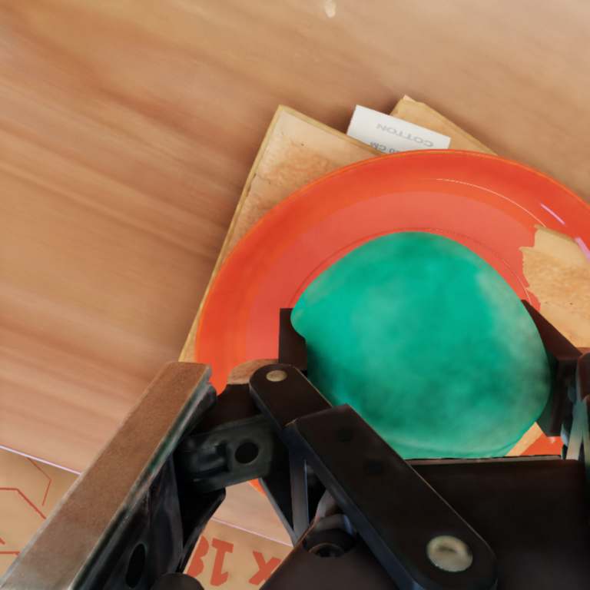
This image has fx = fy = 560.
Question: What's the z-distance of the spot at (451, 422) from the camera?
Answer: 4.8 inches

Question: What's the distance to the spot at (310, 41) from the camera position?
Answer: 8.9 inches

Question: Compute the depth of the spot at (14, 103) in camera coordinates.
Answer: 9.3 inches

